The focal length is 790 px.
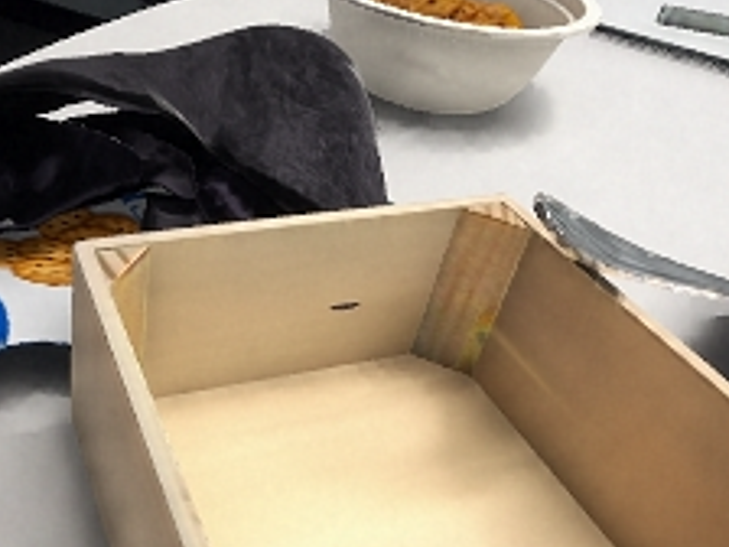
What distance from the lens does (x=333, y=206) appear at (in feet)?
0.84

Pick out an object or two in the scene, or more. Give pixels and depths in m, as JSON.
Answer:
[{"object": "dark grey cloth", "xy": [261, 109], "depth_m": 0.279}, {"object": "wooden box", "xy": [460, 486], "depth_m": 0.229}]

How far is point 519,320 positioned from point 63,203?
0.468ft

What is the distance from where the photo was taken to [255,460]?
0.22 metres

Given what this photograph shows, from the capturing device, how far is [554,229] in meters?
0.20

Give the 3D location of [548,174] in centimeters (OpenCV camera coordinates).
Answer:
(8.5, -4.9, 40.7)

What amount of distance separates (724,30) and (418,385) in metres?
0.48

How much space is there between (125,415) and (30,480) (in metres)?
0.06

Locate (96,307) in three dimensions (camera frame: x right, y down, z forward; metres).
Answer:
(-0.060, 0.008, 0.167)

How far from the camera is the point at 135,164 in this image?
0.821ft

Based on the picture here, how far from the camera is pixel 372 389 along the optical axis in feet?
0.82

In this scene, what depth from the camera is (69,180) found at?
9.34 inches

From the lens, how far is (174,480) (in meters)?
0.14

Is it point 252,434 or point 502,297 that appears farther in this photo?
point 502,297

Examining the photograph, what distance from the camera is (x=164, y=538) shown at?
0.450ft

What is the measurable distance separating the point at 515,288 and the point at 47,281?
0.14 m
